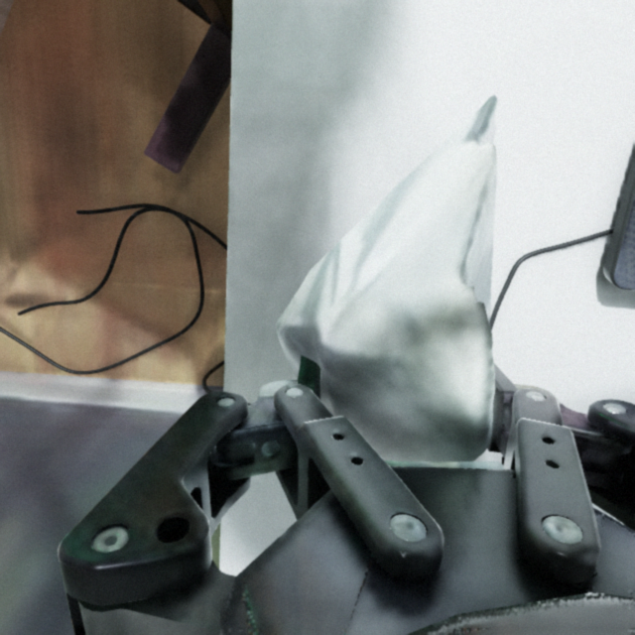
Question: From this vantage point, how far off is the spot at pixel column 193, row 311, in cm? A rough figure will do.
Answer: 105

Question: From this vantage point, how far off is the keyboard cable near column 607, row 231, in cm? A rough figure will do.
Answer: 28

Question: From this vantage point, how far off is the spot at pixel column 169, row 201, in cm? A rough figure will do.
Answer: 97

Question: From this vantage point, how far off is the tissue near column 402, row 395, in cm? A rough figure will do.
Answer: 11

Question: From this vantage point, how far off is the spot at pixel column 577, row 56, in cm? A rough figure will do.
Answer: 25

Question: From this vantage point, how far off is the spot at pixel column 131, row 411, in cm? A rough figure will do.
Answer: 99

